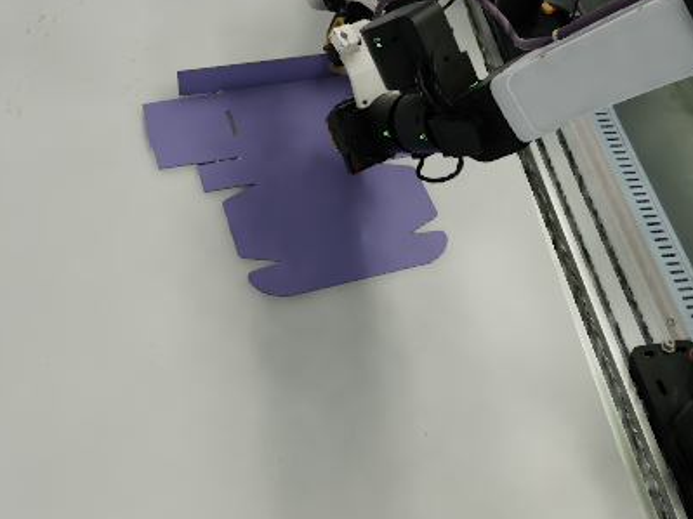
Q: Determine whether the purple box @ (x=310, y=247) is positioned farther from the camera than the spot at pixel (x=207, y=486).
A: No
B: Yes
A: B
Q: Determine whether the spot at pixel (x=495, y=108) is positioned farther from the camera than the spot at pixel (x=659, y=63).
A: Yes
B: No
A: A
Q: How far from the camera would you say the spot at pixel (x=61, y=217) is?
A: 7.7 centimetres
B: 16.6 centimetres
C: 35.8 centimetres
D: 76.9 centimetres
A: D
